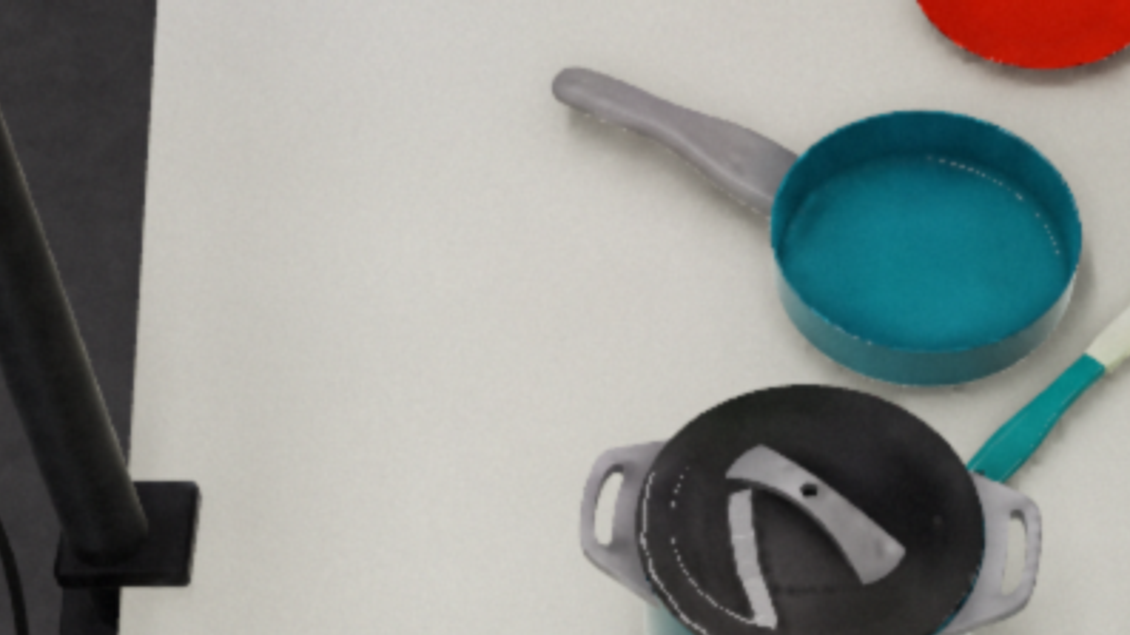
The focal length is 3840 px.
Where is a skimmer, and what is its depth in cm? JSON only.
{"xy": [1117, 343], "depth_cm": 138.4}
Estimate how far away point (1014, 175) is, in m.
1.429
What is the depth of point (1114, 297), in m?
1.407
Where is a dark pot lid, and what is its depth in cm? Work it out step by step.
Position in the image: (789, 516)
Edges: (634, 528), (984, 528)
Span in the image = 984 - 634 = 350 px
True span: about 11.3 cm
Depth = focal length * true span / span in the image = 3840 * 11.3 / 350 = 124.0 cm
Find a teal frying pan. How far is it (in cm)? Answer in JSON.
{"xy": [977, 214], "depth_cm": 142.5}
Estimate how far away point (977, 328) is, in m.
1.395
